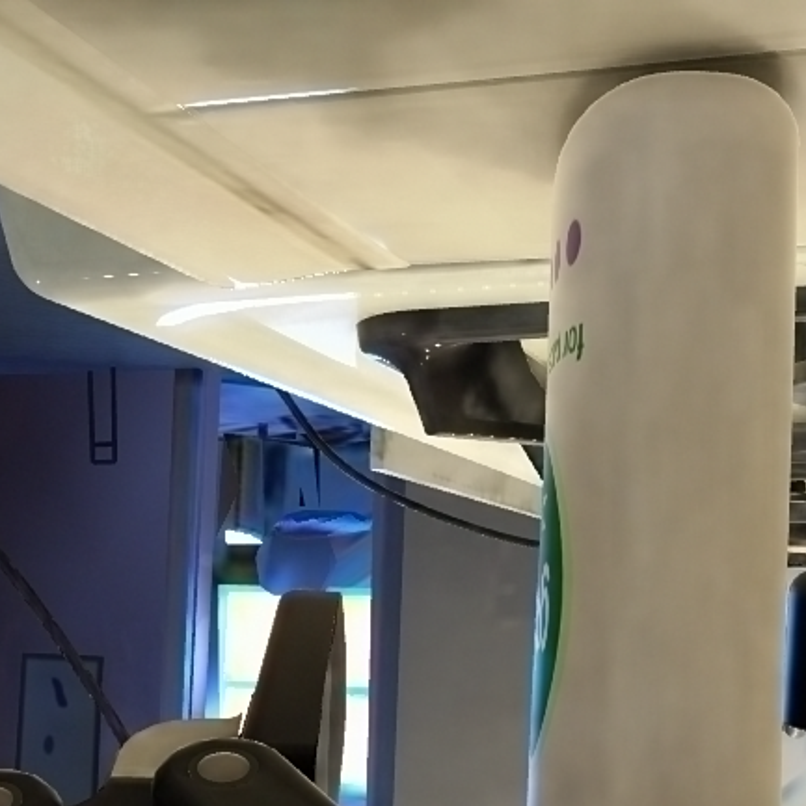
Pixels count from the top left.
Question: How far are you from the surface at (352, 222)? Measure from the fingertips. (Unit: centimetres) Tell me briefly.
Answer: About 9.1 cm straight-line.

Question: Looking at this photo, what's the depth of the surface at (512, 449) (centimetres)? Answer in a sentence.
Answer: I'd say 53.2 cm.

